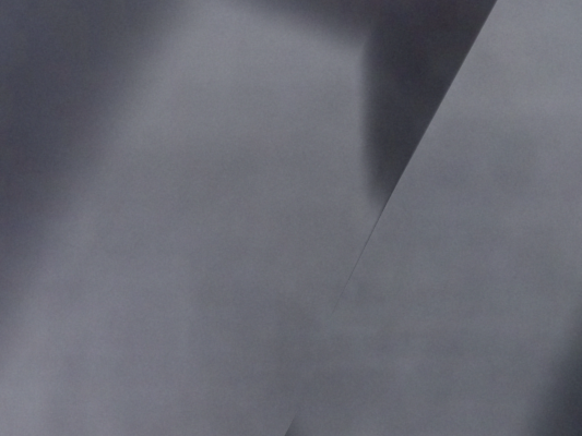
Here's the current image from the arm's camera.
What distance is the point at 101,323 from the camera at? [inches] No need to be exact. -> Approximately 4 inches.
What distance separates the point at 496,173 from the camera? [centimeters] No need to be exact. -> It's about 9 centimeters away.
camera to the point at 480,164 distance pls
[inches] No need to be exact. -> It's about 4 inches away.
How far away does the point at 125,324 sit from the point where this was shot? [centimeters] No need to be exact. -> About 9 centimeters.
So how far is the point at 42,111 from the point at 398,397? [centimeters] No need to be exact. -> I'd say 3 centimeters.
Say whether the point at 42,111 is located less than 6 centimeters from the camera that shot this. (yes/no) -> No
